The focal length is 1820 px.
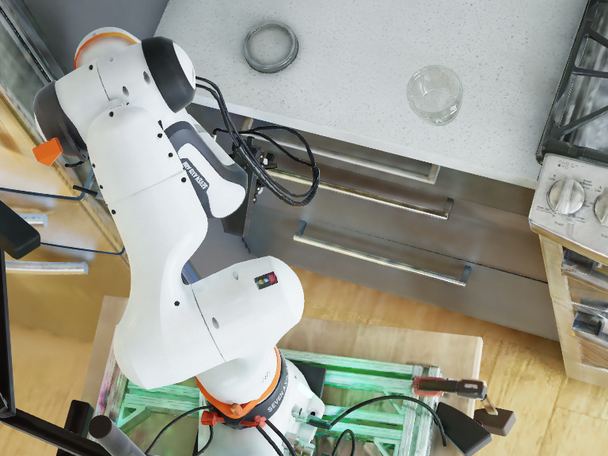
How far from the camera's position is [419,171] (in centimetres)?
291.7

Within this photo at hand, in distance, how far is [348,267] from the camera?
11.620ft

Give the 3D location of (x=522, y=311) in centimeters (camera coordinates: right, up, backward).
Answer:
(40.8, -15.6, -341.1)

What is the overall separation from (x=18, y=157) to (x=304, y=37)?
49.2 centimetres

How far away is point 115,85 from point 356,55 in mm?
617

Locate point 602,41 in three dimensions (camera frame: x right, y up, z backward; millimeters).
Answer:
(451, 282, -2755)

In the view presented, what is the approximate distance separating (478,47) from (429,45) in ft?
0.254

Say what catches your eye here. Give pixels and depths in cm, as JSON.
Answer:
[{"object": "silver ring", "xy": [294, 50], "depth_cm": 288.0}, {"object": "drawer", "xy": [385, 260], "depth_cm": 331.4}, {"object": "range knob", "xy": [571, 192], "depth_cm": 268.3}, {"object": "clear glass container", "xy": [439, 108], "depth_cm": 280.3}]

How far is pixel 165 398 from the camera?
2.701m

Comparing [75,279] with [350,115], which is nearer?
[350,115]

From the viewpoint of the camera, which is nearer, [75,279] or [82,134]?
[82,134]

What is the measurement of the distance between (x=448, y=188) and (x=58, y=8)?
2.341 ft

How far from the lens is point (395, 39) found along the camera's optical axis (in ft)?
9.421

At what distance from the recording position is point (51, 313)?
3.584 metres

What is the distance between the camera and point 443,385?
2.597m

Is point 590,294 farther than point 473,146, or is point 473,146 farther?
point 590,294

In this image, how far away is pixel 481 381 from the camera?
2.584m

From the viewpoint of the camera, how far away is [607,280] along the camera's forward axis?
2.794 meters
